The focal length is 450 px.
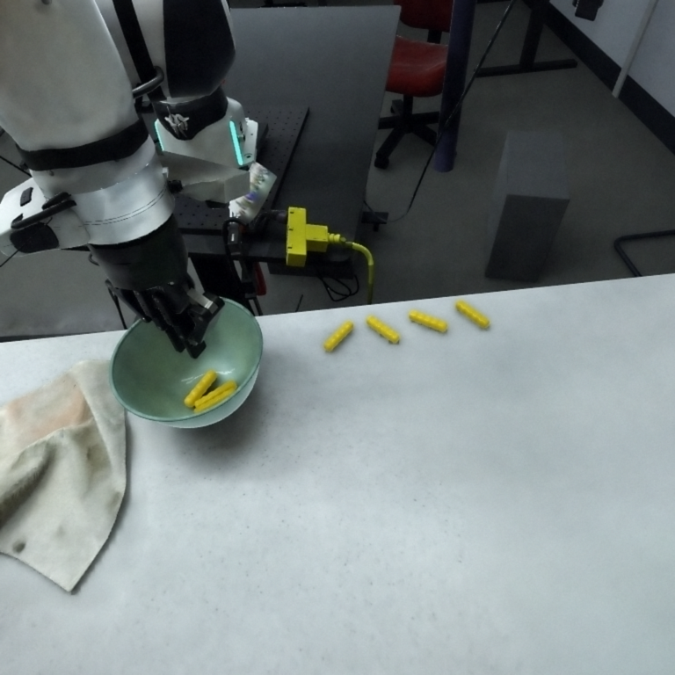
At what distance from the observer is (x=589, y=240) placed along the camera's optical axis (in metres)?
1.929

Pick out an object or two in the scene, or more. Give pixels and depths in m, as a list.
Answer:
- grey box (531, 168): 1.601 m

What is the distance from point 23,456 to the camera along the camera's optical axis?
493mm

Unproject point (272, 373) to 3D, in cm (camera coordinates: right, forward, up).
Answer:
(-8.2, 57.4, -4.6)

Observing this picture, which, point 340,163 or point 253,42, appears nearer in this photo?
point 340,163

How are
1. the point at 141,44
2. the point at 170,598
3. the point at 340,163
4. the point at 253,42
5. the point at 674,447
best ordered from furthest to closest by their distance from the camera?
the point at 253,42, the point at 340,163, the point at 674,447, the point at 170,598, the point at 141,44

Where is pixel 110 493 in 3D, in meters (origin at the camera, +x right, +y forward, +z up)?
(-0.242, 0.481, -0.166)

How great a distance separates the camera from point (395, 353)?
22.88 inches

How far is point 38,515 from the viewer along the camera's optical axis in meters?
0.475

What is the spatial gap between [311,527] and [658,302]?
1.756ft

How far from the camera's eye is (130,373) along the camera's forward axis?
51.3 centimetres

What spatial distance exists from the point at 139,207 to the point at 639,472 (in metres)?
0.535

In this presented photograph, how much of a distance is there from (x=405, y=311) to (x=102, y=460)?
0.411 meters

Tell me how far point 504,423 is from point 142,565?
408mm

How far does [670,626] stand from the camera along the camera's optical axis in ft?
1.278

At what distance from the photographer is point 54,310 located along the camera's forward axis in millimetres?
1875

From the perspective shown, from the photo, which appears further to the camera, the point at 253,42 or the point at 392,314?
the point at 253,42

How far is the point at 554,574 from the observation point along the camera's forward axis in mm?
419
